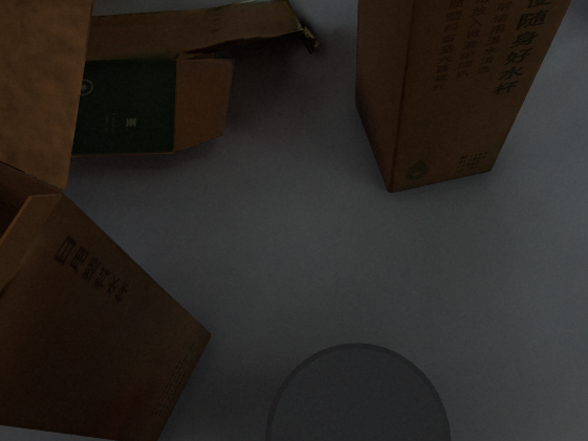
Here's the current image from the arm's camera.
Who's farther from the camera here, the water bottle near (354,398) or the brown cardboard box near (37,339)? The brown cardboard box
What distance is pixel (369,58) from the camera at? 33.9cm
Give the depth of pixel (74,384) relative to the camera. 24.3cm
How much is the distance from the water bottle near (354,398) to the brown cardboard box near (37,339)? 9.2cm
